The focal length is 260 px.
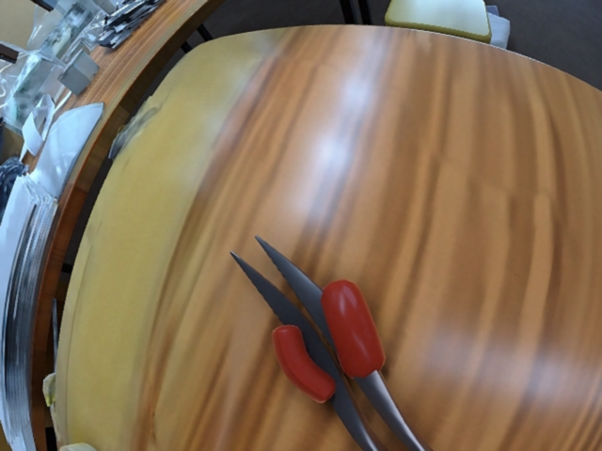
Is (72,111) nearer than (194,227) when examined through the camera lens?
No

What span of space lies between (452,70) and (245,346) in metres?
0.137

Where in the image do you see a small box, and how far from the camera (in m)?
[83, 63], 0.241 m

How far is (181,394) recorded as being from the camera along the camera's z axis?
0.265 feet

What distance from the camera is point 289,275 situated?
0.074 m

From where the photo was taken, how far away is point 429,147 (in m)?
0.081

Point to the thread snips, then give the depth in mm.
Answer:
(356,341), 59 mm

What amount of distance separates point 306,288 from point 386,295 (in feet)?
0.077

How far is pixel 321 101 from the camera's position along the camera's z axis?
0.101 metres

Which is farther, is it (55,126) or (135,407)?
(55,126)

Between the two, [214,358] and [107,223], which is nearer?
[214,358]

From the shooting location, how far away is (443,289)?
6.7 centimetres

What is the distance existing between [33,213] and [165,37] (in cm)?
21.6

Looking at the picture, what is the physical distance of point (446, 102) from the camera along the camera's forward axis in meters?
0.083

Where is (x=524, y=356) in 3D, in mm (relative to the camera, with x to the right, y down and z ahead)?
(67, 39, 51)

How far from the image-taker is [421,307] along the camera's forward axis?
0.067m

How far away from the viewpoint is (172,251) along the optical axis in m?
0.102

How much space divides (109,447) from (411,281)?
18.1 centimetres

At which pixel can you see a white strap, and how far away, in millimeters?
(30, 129), 268 millimeters

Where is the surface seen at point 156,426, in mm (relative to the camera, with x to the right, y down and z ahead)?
(-64, 89, 79)
